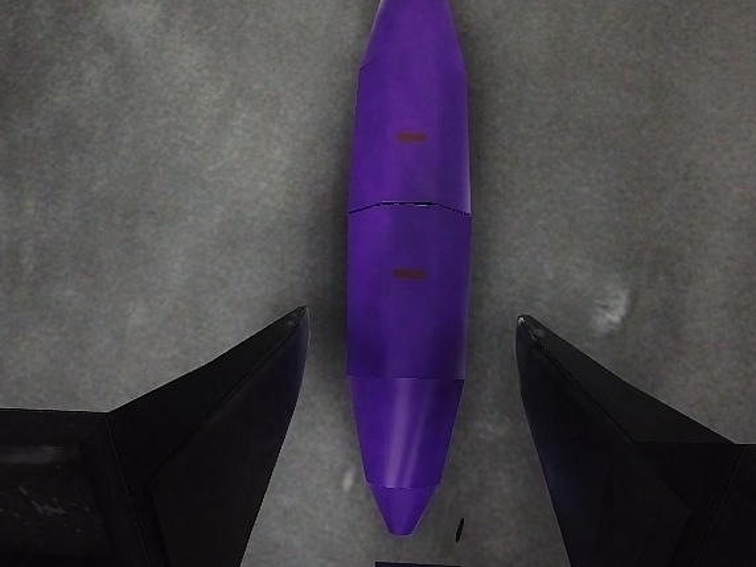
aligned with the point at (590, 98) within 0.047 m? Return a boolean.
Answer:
false
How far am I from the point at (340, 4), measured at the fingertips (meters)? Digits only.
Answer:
0.117
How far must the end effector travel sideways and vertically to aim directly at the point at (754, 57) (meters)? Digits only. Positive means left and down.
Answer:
-0.113, -0.061
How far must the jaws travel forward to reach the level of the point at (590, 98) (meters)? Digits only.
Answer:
0.066
